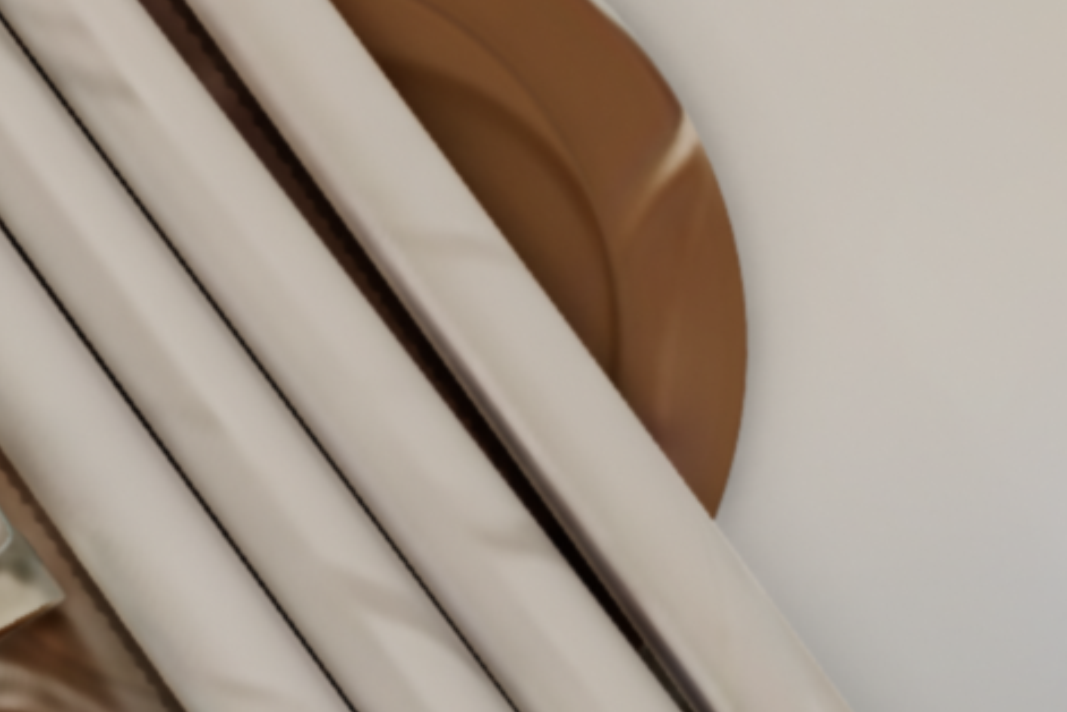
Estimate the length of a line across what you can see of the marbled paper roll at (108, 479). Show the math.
Physical span ≈ 3.9 cm
Opposite edges: (52, 521), (157, 444)
Apparent span = √((157 − 52)² + (521 − 444)²) = 130 px
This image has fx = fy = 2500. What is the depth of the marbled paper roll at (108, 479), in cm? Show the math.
Distance = focal length × physical span ÷ apparent span = 2500 × 3.9 ÷ 130 = 75.0 cm
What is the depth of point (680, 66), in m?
0.831
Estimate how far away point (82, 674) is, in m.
0.769
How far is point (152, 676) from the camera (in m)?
0.763
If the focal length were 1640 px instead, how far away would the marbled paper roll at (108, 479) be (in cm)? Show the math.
Distance = focal length × physical span ÷ apparent span = 1640 × 3.9 ÷ 130 = 49.2 cm
